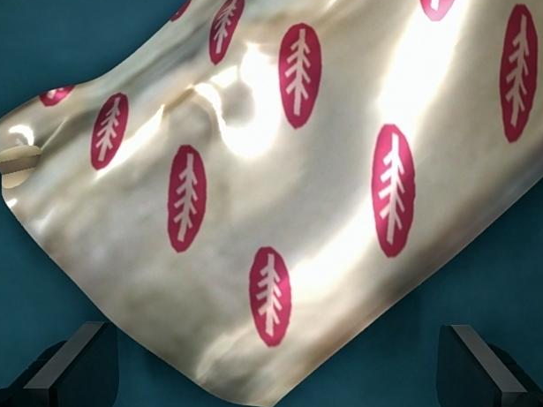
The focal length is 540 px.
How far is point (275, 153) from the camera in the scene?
121mm

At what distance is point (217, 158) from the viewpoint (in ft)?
0.41

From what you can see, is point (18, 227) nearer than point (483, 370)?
No

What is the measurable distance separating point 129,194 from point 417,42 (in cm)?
7.2

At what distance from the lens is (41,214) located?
124mm

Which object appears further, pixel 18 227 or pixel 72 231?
pixel 18 227

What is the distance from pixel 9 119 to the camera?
134 mm

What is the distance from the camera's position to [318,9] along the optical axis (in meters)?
0.11

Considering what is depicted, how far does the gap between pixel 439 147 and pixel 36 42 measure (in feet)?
0.34

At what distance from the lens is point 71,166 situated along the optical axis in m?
0.13

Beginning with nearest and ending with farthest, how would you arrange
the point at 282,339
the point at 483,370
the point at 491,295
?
the point at 483,370, the point at 282,339, the point at 491,295

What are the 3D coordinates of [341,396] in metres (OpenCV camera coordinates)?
(0.021, 0.059, 0.163)

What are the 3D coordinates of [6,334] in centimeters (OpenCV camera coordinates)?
(-7.4, 3.7, 15.4)

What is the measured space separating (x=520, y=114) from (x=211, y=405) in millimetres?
117

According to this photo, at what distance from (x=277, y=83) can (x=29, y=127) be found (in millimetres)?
64

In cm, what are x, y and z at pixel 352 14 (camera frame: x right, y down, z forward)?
(1.7, -4.0, 11.2)

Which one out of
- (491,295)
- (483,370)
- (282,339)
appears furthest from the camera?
(491,295)

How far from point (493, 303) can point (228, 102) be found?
0.331 ft

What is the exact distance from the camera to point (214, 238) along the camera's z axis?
12.5 centimetres

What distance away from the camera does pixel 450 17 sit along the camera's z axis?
111 mm

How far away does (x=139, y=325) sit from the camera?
125mm

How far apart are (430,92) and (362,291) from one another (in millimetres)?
50

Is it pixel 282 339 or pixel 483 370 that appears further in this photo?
pixel 282 339
